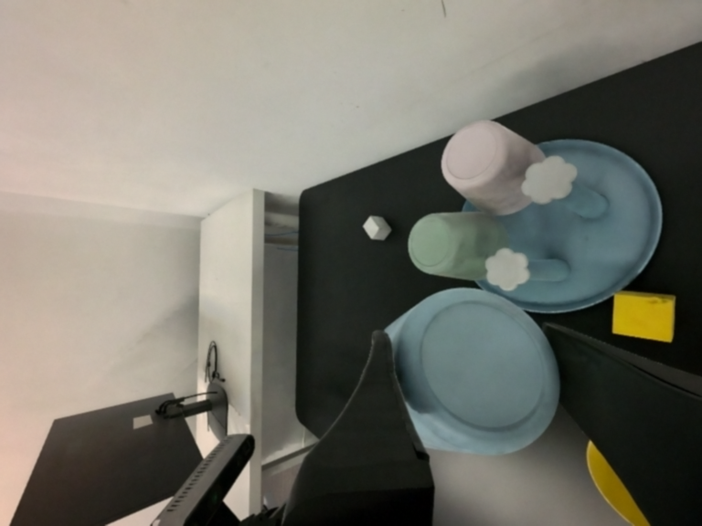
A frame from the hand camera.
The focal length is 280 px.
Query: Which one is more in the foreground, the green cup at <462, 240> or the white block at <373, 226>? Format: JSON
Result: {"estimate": "green cup"}
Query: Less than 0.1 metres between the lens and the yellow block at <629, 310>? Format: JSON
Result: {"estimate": false}
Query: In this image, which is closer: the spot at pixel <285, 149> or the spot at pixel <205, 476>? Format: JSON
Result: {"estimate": "spot at pixel <205, 476>"}
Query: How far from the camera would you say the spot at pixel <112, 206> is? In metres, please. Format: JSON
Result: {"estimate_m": 1.007}
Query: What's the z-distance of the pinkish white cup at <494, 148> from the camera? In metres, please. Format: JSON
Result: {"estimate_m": 0.220}
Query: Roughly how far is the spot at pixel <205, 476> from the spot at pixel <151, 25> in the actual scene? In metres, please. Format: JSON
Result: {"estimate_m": 0.360}
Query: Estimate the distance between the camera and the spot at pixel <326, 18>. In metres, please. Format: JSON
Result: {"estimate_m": 0.223}
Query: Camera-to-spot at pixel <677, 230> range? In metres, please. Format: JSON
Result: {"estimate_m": 0.237}
